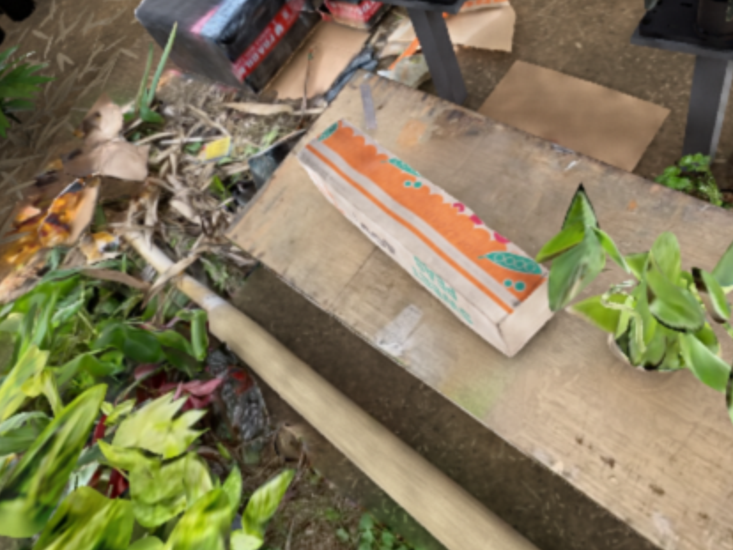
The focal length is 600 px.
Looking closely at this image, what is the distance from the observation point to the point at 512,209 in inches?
31.76

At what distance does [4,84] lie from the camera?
70.85 inches

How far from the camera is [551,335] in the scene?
0.710 m

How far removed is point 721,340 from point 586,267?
0.292 metres

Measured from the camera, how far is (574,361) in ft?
2.249

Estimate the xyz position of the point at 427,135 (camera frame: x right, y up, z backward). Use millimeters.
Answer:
(94, 210, -919)

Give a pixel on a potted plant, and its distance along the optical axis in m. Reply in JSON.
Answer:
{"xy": [645, 319], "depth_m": 0.522}

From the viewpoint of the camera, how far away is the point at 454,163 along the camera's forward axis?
877 millimetres

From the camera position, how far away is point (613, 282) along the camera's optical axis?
0.712 metres

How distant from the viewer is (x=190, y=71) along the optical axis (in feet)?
5.751

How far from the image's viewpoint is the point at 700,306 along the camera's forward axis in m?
0.444

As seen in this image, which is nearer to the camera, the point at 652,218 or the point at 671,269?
the point at 671,269

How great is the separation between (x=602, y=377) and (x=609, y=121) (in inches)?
26.05

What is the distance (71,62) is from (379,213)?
1679 mm

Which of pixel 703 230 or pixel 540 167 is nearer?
pixel 703 230

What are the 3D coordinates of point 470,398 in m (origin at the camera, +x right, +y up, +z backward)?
(0.126, -0.150, -0.710)

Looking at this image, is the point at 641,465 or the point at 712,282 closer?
the point at 712,282

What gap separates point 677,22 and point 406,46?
72.4 centimetres
